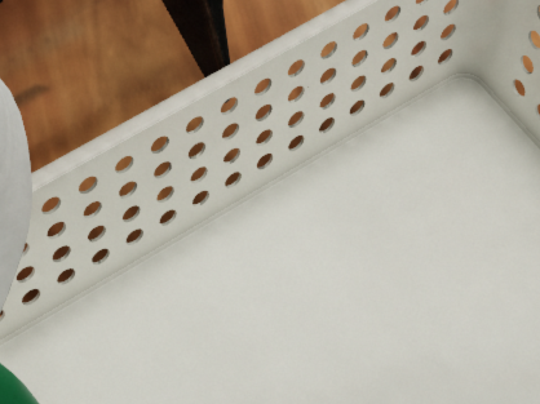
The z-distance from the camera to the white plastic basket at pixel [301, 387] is sixty-three centimetres.
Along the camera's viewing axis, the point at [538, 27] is sixty-five centimetres out.
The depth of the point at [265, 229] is sixty-six centimetres.
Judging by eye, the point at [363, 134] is sixty-nine centimetres from the camera.
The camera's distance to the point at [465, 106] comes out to seventy centimetres.
